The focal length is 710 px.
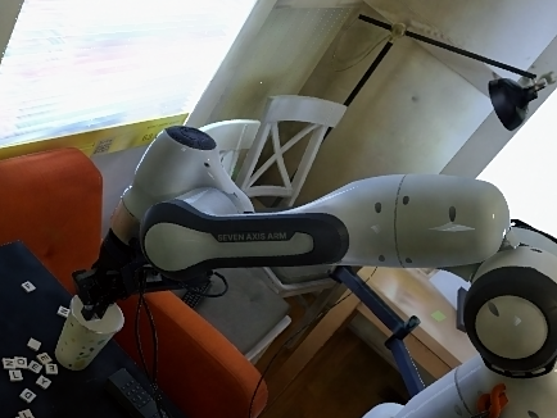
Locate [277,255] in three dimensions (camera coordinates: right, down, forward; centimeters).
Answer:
(-0.1, 5.4, 81.0)

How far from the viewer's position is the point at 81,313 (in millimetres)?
1082

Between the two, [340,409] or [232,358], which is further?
[340,409]

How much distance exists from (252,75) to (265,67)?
77mm

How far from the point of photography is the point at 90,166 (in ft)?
5.450

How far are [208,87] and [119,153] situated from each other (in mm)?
402

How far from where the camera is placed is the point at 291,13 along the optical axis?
2459mm

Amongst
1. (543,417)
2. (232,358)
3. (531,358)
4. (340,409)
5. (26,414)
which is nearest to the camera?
(531,358)

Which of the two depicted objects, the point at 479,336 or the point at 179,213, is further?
the point at 179,213

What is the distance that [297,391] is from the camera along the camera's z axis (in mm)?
2789

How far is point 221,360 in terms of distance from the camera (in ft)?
5.456

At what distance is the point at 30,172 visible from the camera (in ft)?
4.951

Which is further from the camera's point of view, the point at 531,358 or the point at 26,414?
the point at 26,414

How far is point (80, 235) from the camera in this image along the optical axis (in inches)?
65.45

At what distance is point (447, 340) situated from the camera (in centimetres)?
218.2

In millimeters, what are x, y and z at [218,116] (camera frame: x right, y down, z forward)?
(-215, -330, 2559)

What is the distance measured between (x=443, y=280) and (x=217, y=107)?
0.983m

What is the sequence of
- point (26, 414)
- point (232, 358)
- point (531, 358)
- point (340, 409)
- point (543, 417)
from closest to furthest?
point (531, 358) → point (543, 417) → point (26, 414) → point (232, 358) → point (340, 409)

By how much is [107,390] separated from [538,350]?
691 mm

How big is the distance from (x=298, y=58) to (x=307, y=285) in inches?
35.66

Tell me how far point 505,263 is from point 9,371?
2.396 ft

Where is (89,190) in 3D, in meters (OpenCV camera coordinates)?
(-0.444, -0.044, 1.649)

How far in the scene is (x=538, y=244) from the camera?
0.800 m
